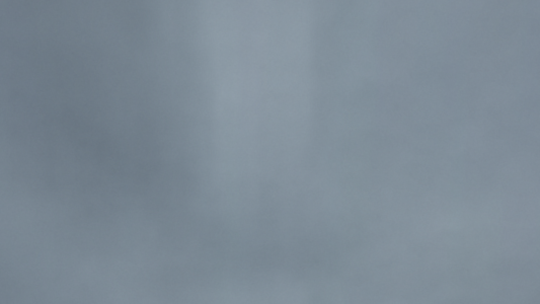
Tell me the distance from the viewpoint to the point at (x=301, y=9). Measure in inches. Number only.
3.9
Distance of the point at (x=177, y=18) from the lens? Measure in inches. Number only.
3.9
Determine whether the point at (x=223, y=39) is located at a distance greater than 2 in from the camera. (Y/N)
Y.
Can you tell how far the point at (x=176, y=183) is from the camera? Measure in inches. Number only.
4.2
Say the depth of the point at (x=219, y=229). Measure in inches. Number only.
4.3
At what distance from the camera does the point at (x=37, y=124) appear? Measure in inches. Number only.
4.1
